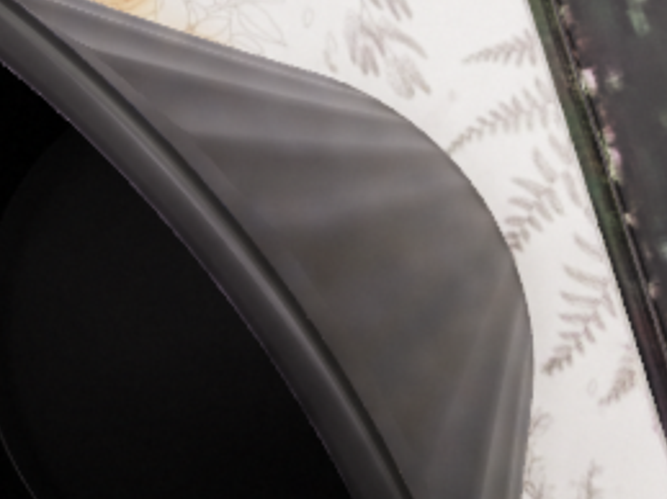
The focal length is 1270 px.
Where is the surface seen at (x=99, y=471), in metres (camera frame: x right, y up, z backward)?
(-0.078, -0.074, -0.422)

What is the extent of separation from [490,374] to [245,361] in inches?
6.83

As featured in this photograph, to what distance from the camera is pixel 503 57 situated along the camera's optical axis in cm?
37.5

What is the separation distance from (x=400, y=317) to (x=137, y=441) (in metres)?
0.260

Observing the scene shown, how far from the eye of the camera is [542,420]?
0.386m

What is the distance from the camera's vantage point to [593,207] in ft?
1.269

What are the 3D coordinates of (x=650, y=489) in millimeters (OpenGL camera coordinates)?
(97, -74, -380)

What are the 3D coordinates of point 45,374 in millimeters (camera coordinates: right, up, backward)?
(-95, -42, -422)

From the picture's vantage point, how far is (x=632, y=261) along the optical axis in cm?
38.4

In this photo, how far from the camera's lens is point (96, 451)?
0.421m

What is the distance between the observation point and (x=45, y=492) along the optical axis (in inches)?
16.93

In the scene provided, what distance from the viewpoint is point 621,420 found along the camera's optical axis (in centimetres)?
38.0

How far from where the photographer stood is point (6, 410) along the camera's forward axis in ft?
1.408

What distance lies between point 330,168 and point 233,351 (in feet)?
0.675

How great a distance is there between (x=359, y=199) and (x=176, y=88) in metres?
0.050

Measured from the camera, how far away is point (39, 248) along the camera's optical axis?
416 mm
